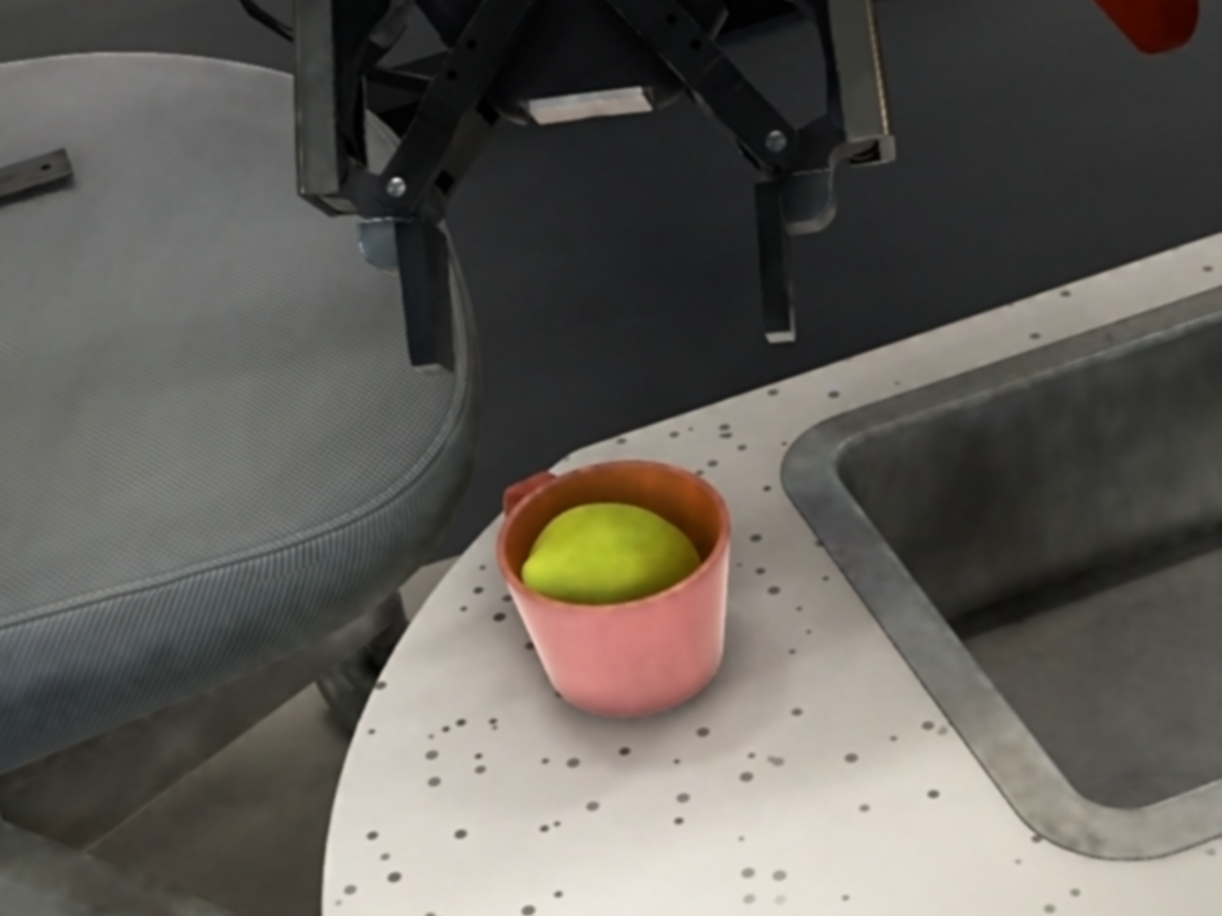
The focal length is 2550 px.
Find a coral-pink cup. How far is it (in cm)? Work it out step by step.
Location: (594, 646)
Edge pixels: (602, 714), (618, 461)
Size in pixels = √((618 - 602)² + (714 - 461)²) = 254 px
True size ≈ 6.5 cm
Distance = focal length × true size / size in pixels = 2550 × 6.5 / 254 = 65.3 cm
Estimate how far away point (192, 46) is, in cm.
223.0
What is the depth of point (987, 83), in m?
1.960
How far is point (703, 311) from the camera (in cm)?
177.1
